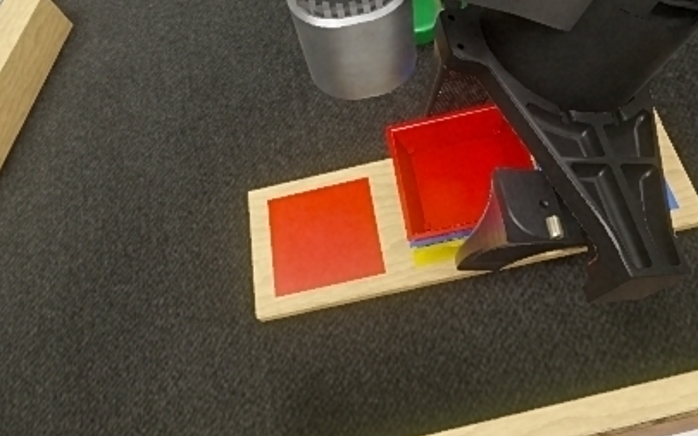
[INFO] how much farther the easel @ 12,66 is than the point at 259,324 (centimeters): 8.3
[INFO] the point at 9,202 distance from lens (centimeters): 33.6
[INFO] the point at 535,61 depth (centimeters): 15.1
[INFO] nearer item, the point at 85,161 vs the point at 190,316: point at 190,316
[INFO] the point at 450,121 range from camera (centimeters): 24.8
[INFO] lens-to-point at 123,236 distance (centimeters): 30.7
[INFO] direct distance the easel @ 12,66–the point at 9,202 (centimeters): 8.5
